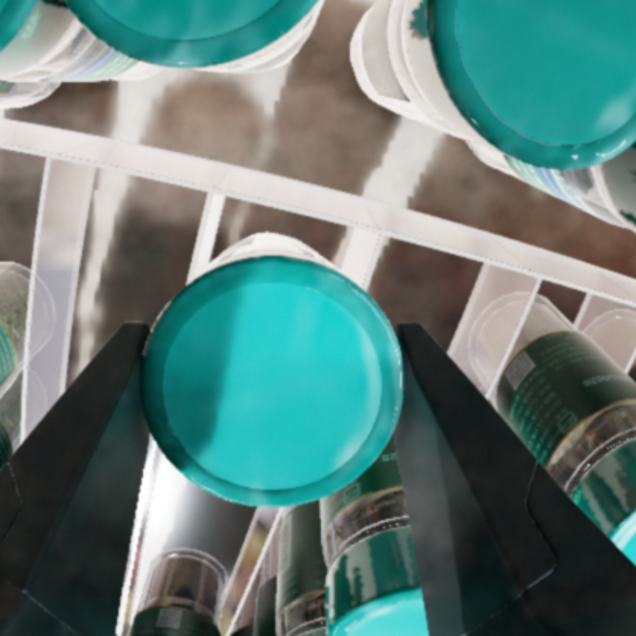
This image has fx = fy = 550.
Quick check: width of the green topped spice jar @ [321, 375]?
A) 25 millimeters
B) 41 millimeters
=> B) 41 millimeters
